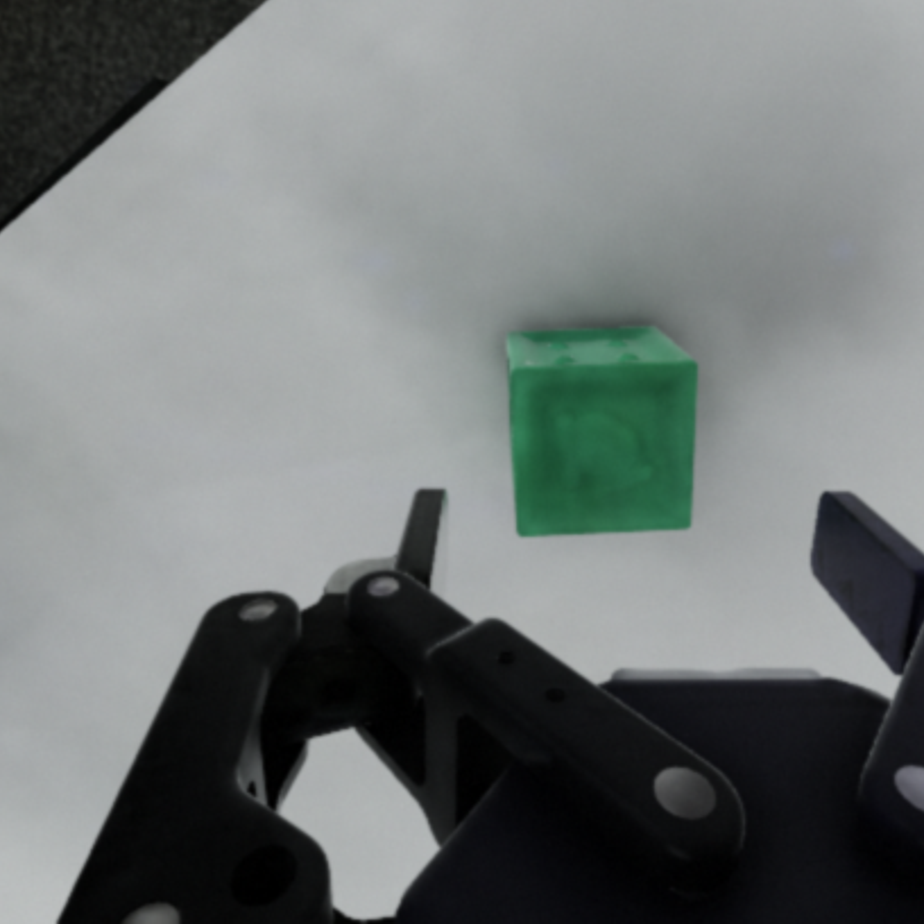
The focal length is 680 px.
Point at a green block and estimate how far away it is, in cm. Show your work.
Location: (628, 467)
Opposite edges: (510, 434), (695, 427)
Size in the image = √((695 - 510)² + (434 - 427)²) = 185 px
Real size ≈ 5.5 cm
Distance from the camera = focal length × real size / size in the image = 680 × 5.5 / 185 = 20.2 cm
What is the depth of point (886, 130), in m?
0.232
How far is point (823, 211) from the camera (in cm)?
23.8
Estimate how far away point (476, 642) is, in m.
0.090
